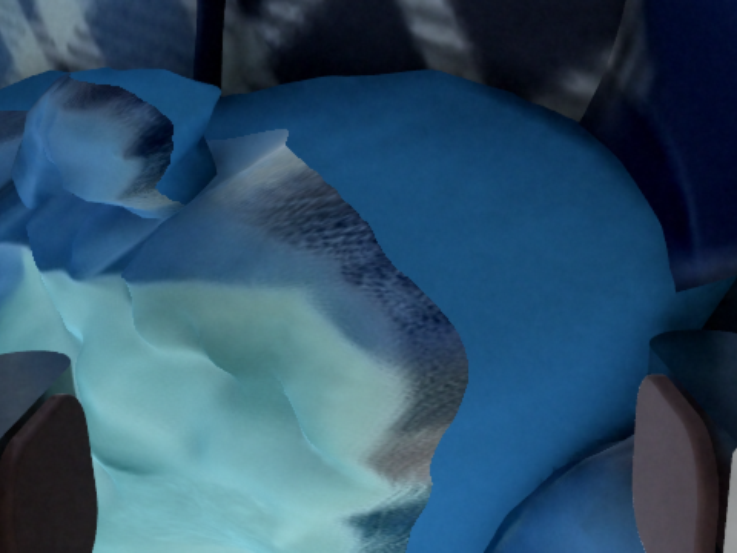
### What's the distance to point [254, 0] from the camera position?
18.2 cm

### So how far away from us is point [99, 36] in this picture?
23.4 cm

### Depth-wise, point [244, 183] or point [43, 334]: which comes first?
Point [244, 183]

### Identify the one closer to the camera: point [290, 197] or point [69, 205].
Point [290, 197]

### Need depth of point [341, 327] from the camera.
13.7 cm

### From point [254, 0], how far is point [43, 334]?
11.0 cm

